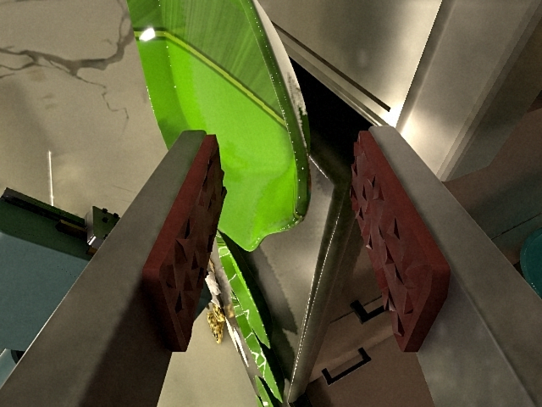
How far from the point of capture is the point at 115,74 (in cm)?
61.1

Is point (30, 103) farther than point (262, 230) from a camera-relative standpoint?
Yes

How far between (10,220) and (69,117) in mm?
552

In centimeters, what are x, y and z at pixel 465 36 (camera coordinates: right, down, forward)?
(7.1, -6.1, 11.5)

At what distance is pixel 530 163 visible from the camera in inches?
15.52

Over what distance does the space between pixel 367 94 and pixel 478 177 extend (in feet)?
0.819

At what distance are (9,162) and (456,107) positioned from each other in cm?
77.8

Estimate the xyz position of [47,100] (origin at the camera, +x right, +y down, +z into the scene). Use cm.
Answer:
(-41.5, -19.1, 58.8)

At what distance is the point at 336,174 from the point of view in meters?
0.214

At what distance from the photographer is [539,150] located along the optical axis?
37.8 centimetres

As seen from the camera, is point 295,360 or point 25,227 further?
point 295,360

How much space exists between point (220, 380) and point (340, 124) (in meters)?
1.191

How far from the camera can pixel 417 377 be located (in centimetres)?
68.9

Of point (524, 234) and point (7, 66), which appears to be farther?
point (524, 234)

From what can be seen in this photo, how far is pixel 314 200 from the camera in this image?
25.0cm

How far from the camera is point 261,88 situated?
0.384 feet

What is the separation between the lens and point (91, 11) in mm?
531
